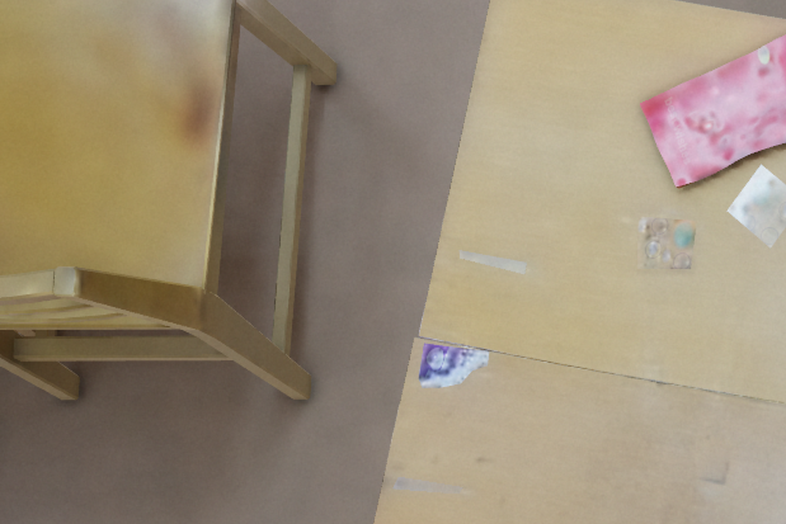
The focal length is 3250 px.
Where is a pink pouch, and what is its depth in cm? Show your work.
Position in the image: (728, 126)
Edges: (720, 67), (759, 150)
Size in pixels = √((759 − 720)² + (150 − 67)²) = 92 px
Actual size ≈ 11.1 cm
Depth = focal length × actual size / size in pixels = 3250 × 11.1 / 92 = 392.1 cm
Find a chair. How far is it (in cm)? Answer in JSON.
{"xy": [158, 102], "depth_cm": 419.1}
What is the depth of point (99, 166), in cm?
419.3
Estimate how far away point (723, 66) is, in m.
3.727
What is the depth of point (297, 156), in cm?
449.9
